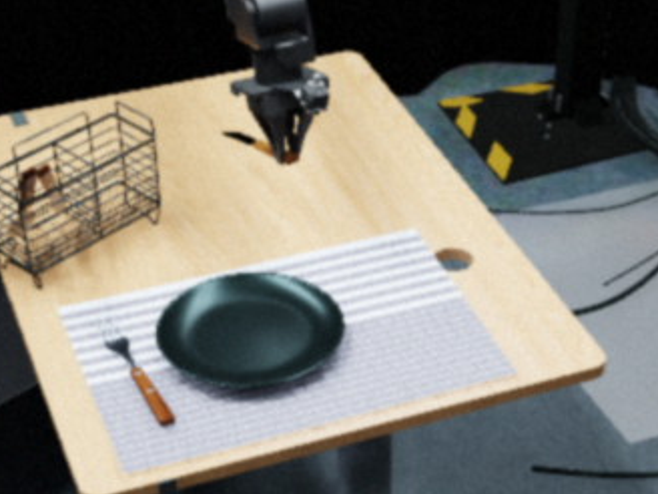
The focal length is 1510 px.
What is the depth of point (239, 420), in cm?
160.8
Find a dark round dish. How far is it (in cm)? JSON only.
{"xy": [207, 330], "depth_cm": 171.4}
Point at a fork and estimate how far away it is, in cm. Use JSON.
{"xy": [161, 410], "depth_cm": 160.6}
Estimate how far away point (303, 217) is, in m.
1.90
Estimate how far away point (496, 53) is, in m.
3.53
